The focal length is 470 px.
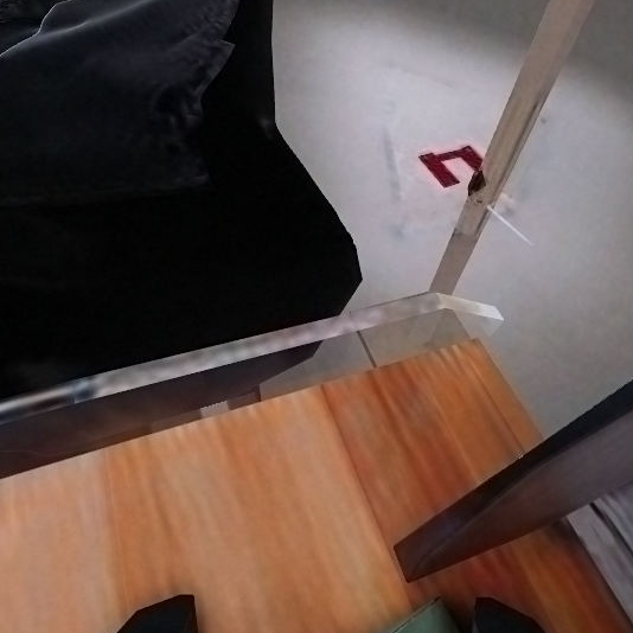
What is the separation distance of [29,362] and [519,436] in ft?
0.929

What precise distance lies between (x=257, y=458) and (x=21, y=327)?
0.692 ft

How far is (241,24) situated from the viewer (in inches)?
12.88

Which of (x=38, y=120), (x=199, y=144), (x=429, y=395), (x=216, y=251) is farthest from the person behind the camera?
(x=216, y=251)

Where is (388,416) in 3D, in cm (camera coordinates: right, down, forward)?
(2.1, 2.9, 13.5)

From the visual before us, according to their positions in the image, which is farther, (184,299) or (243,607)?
(184,299)

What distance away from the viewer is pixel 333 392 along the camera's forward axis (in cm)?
13.9

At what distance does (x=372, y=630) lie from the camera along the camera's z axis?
0.104 meters

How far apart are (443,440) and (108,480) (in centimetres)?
8.9

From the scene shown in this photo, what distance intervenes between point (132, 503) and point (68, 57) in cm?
17.5

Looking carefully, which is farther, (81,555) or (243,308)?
(243,308)

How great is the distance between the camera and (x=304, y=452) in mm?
128

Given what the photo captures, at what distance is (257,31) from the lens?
33.6 centimetres

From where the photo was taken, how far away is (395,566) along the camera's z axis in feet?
0.367

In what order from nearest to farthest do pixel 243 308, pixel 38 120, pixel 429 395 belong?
pixel 429 395, pixel 38 120, pixel 243 308

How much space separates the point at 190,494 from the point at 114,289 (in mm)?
199

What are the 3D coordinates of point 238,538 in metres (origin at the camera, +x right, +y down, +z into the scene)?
(-0.018, 0.054, 0.114)

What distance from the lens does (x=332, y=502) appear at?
120 mm

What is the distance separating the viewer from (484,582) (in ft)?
0.363

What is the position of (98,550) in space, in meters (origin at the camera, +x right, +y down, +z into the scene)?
(-0.050, 0.054, 0.112)

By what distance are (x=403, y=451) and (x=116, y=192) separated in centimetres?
15.0

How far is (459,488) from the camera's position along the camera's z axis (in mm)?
124

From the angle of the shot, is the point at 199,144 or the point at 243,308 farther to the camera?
the point at 243,308
